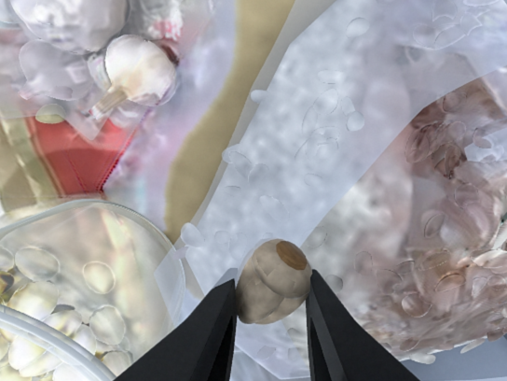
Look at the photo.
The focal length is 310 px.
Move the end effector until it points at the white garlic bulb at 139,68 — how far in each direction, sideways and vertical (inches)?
3.0 inches left, then 2.4 inches up
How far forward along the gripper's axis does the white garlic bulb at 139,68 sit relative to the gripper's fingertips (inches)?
3.8 inches
